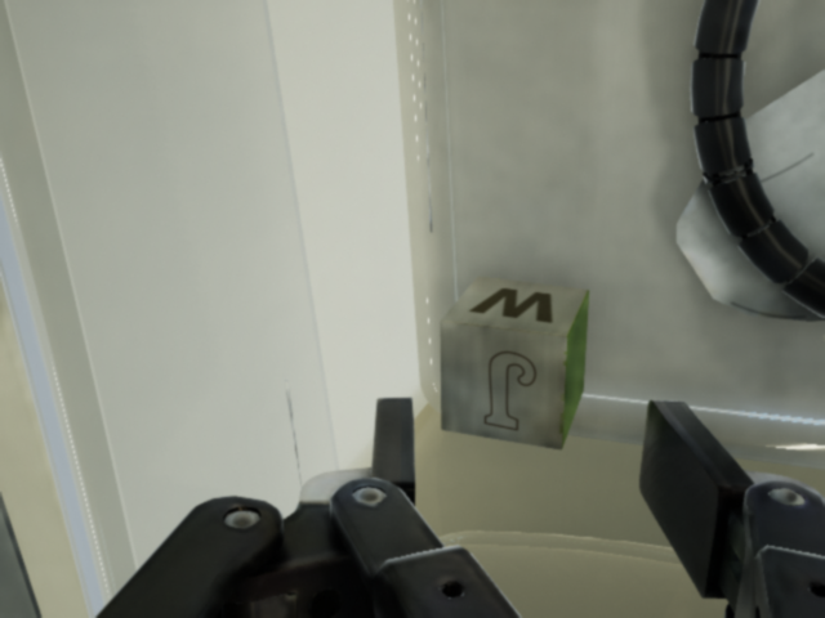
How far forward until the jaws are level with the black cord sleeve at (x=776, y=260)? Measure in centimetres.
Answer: That'd be 1.2 cm.
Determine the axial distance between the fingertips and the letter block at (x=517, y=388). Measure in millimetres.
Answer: The letter block at (x=517, y=388) is 15 mm ahead.
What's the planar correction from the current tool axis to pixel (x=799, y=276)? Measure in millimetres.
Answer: The alignment correction needed for pixel (x=799, y=276) in gripper coordinates is 60 mm to the right and 32 mm up.
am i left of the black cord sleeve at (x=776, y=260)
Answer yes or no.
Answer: yes
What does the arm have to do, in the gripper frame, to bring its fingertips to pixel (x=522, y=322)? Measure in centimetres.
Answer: The fingertips will meet pixel (x=522, y=322) after a gripper-frame move of 0.2 cm to the right, 2.0 cm up and 1.8 cm forward.
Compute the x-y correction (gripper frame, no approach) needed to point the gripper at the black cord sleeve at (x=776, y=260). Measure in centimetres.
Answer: The gripper should go 5.5 cm to the right and 3.5 cm up.
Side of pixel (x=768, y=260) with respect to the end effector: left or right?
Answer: Pixel (x=768, y=260)? right.
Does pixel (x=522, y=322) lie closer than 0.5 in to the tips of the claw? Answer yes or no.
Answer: no
